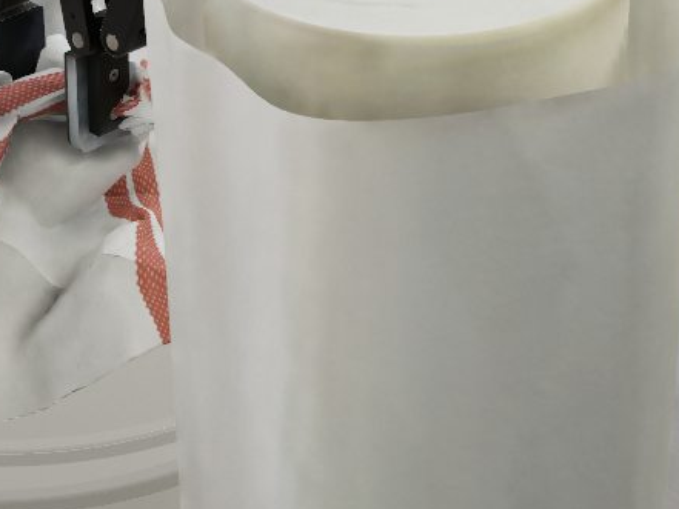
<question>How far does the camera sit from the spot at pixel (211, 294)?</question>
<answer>That's 54.8 cm.</answer>
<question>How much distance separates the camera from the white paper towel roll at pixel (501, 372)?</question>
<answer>The camera is 52.5 cm from the white paper towel roll at pixel (501, 372).</answer>
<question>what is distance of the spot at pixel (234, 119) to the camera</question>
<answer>Depth: 50.8 cm.</answer>
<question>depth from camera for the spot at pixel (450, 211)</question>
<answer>Maybe 49.7 cm.</answer>
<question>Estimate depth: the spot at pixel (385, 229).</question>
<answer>The spot at pixel (385, 229) sits about 49.6 cm away.</answer>
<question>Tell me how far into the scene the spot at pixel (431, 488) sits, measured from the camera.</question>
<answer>About 53.6 cm from the camera.</answer>
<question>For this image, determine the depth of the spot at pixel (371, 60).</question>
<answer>Roughly 51.7 cm.</answer>
